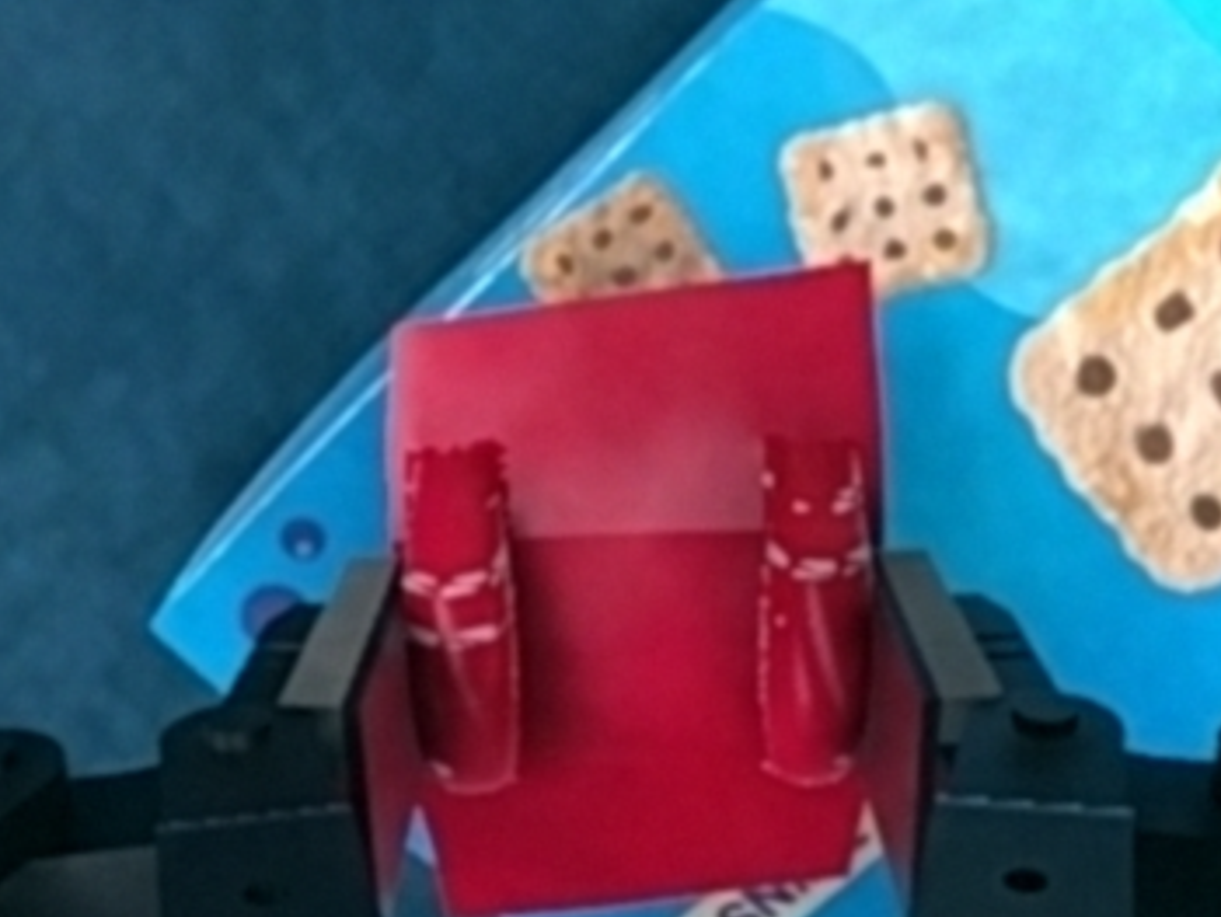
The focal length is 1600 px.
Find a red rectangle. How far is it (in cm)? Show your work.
Location: (566, 646)
Edge pixels: (404, 619), (871, 569)
Apparent size = sqrt((871 - 404)^2 + (619 - 569)^2) = 470 px
Real size: about 4.2 cm
Depth = focal length * real size / apparent size = 1600 * 4.2 / 470 = 14.3 cm
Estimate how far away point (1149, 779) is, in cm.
11.3
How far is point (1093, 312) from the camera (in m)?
0.196
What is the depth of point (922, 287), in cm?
19.4
